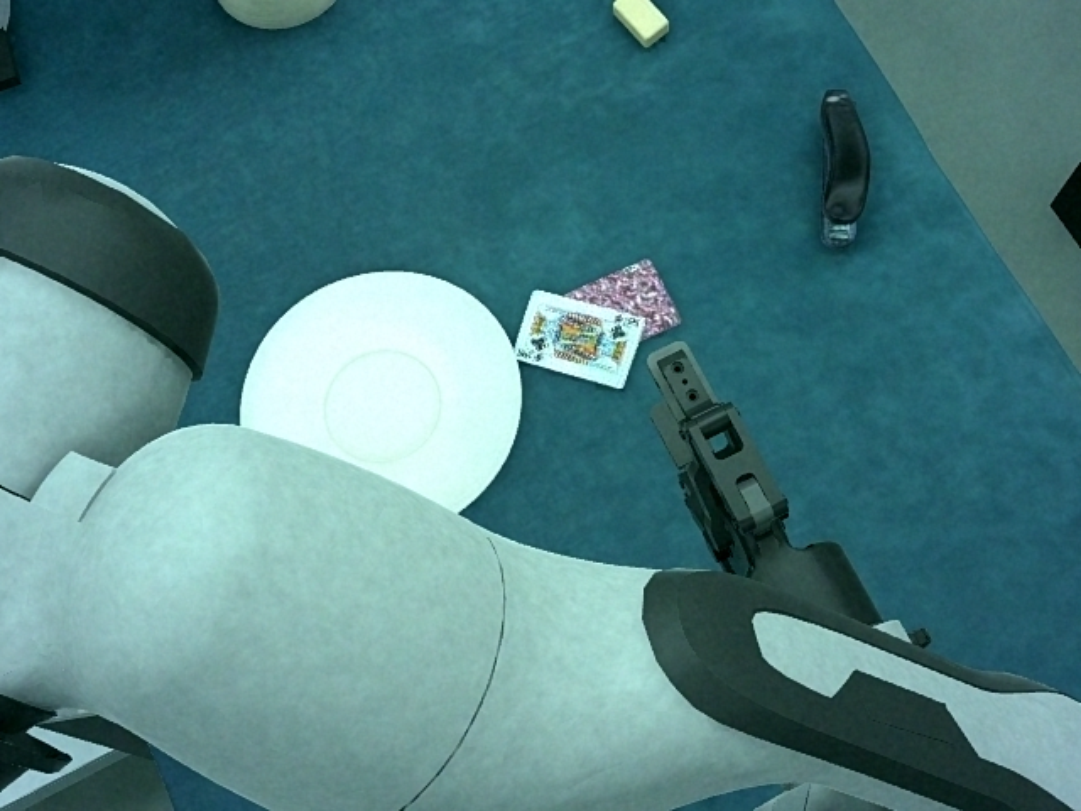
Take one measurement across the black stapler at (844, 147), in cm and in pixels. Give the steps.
Real size: about 11.7 cm
Opposite edges: (844, 89), (846, 246)
Apparent size = sqrt((846 - 844)^2 + (246 - 89)^2) = 157 px
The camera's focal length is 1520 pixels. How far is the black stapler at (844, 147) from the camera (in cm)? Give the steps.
Depth = focal length * real size / apparent size = 1520 * 11.7 / 157 = 113.3 cm
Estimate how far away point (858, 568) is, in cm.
103.9
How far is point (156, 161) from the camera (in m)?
1.190
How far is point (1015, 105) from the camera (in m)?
1.929
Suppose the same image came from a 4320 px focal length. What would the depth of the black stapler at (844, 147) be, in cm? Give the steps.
Depth = focal length * real size / apparent size = 4320 * 11.7 / 157 = 321.9 cm
